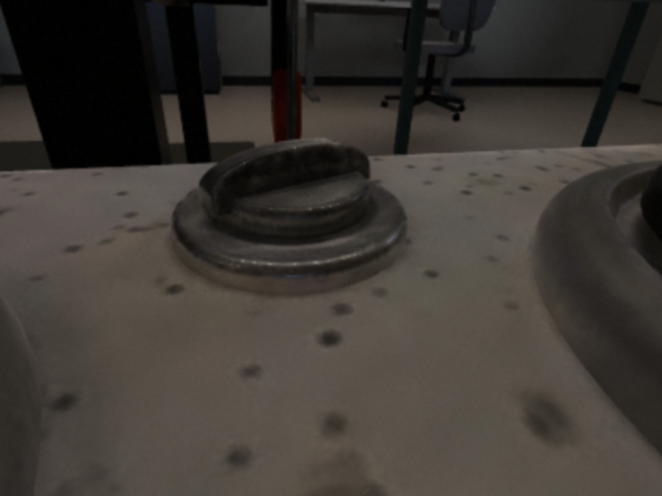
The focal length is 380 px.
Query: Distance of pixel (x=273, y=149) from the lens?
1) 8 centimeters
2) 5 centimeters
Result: 1
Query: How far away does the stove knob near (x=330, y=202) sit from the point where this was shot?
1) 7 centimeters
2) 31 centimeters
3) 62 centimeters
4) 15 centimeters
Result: 1
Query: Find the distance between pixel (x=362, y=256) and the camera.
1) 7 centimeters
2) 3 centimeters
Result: 1
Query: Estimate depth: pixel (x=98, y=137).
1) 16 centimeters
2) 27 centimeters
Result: 2
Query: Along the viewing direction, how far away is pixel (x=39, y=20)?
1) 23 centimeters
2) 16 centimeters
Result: 1
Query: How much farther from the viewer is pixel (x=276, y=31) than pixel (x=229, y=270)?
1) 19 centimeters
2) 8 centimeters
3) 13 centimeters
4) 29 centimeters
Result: 1
